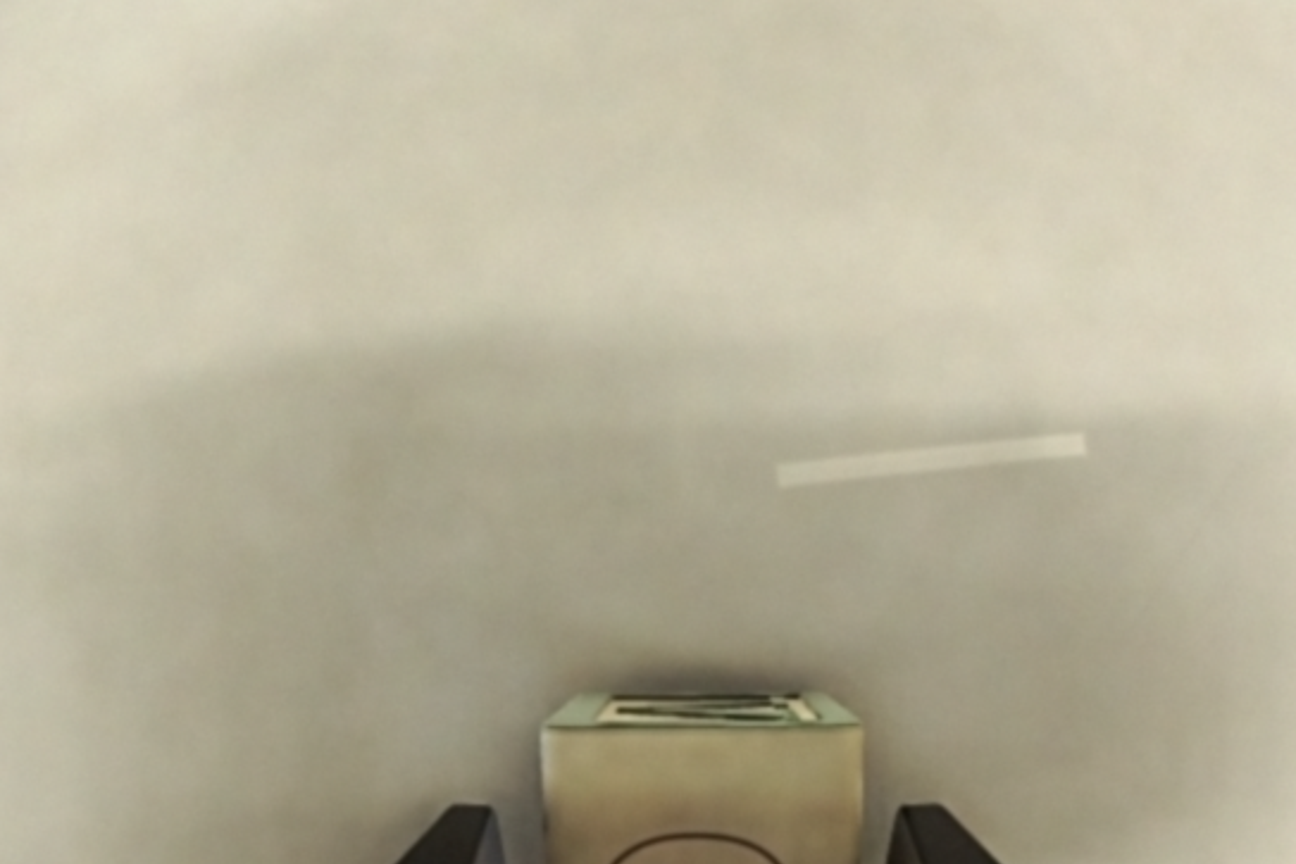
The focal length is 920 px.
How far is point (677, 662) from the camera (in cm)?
11.2
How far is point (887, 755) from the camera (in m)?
0.111
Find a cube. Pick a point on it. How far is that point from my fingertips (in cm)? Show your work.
Where the fingertips would meet: pixel (696, 845), depth ≈ 8.6 cm
Cube: pixel (687, 796), depth ≈ 8.1 cm
Ahead = object depth − fingertip depth = 8.1 − 8.6 = -0.5 cm
Right of the fingertips ≈ -0.1 cm
Down from the fingertips ≈ -0.6 cm
Distance = √(ahead² + right² + down²) = √((-0.5)² + (-0.1)² + (-0.6)²) = 0.8 cm
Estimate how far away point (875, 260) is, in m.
0.114
